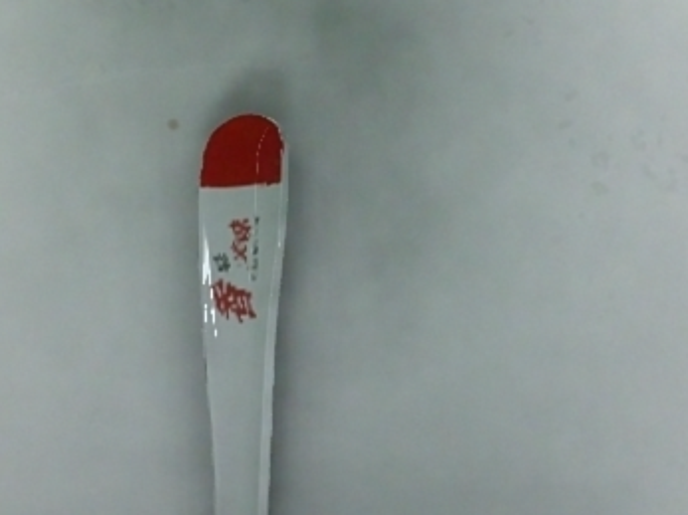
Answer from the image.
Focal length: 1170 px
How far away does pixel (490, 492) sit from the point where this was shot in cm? 23.0
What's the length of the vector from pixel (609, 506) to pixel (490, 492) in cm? 2.3
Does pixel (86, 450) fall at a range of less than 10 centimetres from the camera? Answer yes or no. no
